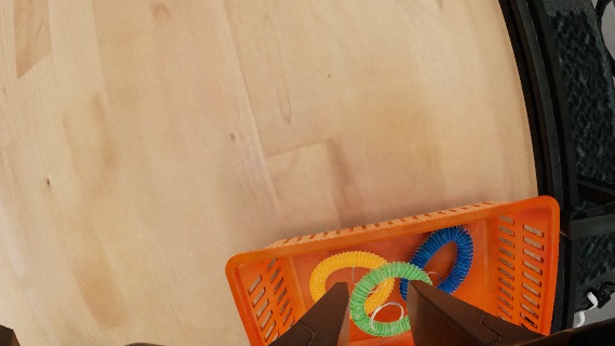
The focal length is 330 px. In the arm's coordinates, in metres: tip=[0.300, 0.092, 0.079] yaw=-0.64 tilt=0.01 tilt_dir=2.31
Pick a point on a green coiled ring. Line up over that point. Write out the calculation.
Green coiled ring: pixel (362, 319)
Going straight down, the gripper lands at: (361, 226)
Offset right in the image ≈ 0.000 m
Offset up in the image ≈ -0.052 m
Image right, in the arm's axes = (cos(yaw), sin(yaw)) = (cos(-0.64), sin(-0.64)) = (0.802, -0.597)
Image up, in the arm's axes = (-sin(yaw), cos(yaw)) = (0.597, 0.802)
Move = offset right × image right + offset up × image up = 0.000 × (0.802, -0.597) + (-0.052) × (0.597, 0.802) = (-0.031, -0.042) m
Target = tip + move = (0.300, 0.092) + (-0.031, -0.042) = (0.269, 0.050) m
Distance to move = √((-0.031)² + (-0.042)²) = 0.052 m
Lined up already (within 0.02 m)? 0.052 ≥ 0.02, so no
